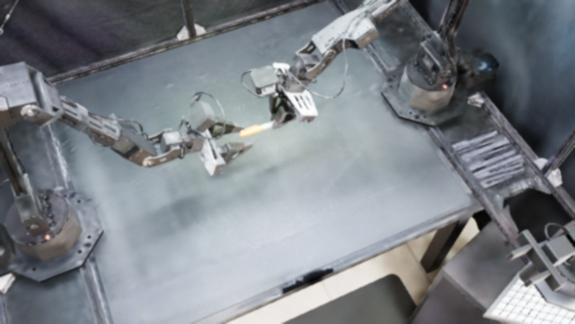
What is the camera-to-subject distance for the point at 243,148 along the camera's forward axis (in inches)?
46.63

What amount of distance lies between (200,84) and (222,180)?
298mm

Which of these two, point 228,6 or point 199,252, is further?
point 228,6

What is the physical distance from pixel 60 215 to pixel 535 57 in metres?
1.07

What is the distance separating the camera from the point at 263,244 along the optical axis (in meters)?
1.19

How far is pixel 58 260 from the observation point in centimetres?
113.9

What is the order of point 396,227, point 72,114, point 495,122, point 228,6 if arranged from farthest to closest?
point 228,6
point 495,122
point 396,227
point 72,114

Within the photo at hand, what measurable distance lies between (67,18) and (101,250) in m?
0.56

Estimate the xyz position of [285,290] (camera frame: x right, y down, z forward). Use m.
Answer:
(-0.005, 0.263, 1.140)

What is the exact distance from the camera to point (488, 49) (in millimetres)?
1465

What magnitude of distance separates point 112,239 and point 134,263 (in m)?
0.08

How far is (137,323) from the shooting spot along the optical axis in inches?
43.26

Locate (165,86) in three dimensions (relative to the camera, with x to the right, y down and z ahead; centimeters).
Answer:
(-31.3, -19.3, 142.7)

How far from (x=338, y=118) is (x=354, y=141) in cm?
7.9

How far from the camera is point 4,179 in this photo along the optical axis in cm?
127.5

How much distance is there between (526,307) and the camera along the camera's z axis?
4.480ft

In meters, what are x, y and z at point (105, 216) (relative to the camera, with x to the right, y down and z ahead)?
(-0.402, 0.120, 1.225)

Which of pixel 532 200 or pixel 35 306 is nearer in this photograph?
pixel 35 306

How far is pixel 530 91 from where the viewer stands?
1310 mm

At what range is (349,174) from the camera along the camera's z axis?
1291mm

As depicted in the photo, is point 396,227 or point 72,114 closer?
point 72,114

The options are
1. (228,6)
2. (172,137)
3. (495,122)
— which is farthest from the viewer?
(228,6)

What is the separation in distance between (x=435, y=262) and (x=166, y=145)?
1137 mm
